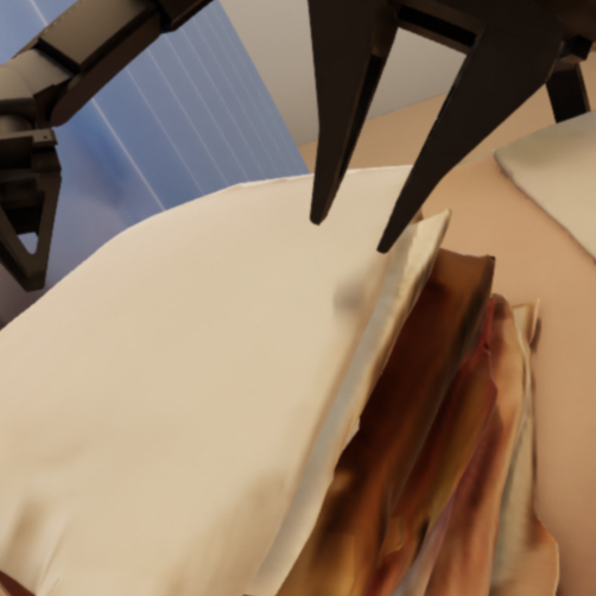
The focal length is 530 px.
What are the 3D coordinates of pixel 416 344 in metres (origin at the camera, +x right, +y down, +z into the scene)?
(0.051, 0.020, 0.224)

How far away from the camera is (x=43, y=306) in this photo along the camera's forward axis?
0.966 ft

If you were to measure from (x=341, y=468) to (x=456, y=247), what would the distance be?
1.015ft

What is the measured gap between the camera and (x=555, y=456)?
24.2 cm

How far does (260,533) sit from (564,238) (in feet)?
1.169

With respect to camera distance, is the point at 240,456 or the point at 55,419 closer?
the point at 240,456

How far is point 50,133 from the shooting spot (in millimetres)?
352

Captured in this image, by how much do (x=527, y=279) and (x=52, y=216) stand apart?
1.142 feet

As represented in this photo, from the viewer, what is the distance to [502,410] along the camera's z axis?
247 mm

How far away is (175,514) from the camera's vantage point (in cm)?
12.3

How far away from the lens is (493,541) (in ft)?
0.622

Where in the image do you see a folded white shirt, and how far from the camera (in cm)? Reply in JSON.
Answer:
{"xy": [181, 494], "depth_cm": 12.9}

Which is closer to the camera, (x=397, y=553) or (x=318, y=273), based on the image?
(x=397, y=553)

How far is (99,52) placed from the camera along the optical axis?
0.428 metres

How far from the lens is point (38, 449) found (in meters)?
0.172

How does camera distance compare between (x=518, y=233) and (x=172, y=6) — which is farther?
(x=172, y=6)

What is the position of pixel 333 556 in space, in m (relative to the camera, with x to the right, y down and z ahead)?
(0.011, 0.074, 0.139)

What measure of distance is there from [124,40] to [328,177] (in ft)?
1.278
